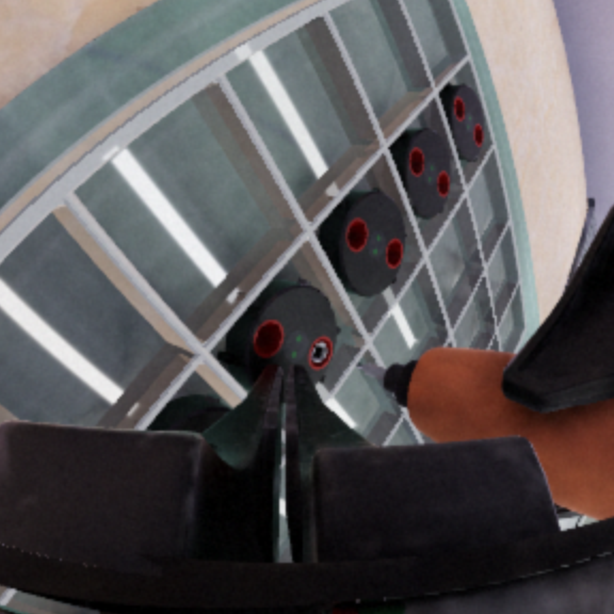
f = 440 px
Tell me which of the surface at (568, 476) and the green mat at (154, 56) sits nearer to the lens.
The surface at (568, 476)
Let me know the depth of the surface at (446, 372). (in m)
0.114 metres
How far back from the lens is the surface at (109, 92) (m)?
0.107 metres
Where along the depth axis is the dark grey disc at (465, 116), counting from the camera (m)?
0.217 metres
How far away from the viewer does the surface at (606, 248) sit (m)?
0.109 metres
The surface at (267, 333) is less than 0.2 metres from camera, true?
Yep
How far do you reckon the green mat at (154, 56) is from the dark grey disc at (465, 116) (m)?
0.173 metres
